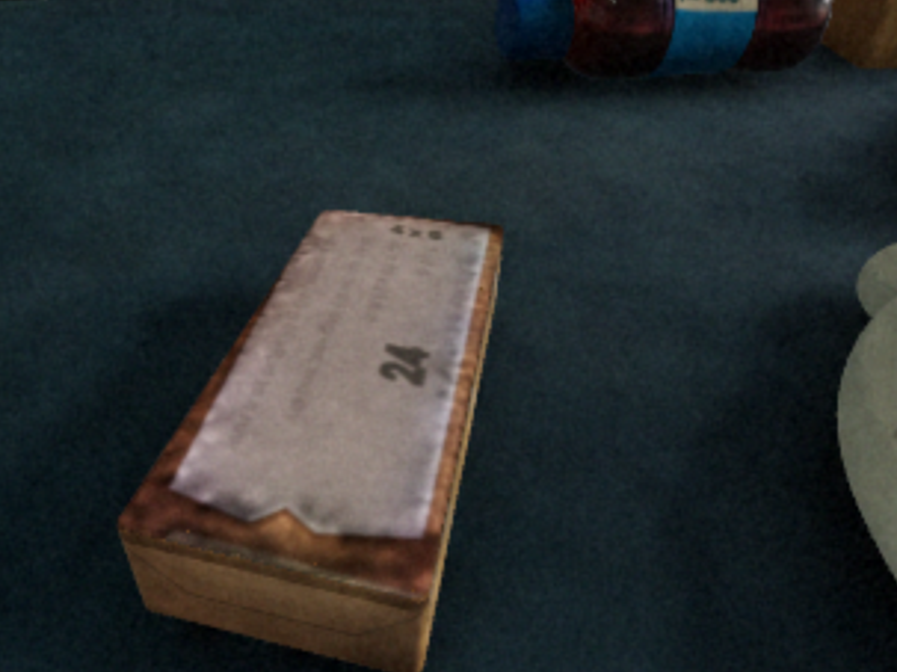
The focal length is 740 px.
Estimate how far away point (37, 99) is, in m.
0.334
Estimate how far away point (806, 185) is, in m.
0.294
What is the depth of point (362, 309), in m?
0.176
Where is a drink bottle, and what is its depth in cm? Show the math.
Pixel: (685, 25)
Endpoints: (574, 17), (831, 12)
Size in pixels = √((831 - 574)² + (17 - 12)²) = 257 px
Actual size ≈ 12.6 cm
Depth = focal length · actual size / size in pixels = 740 · 12.6 / 257 = 36.3 cm
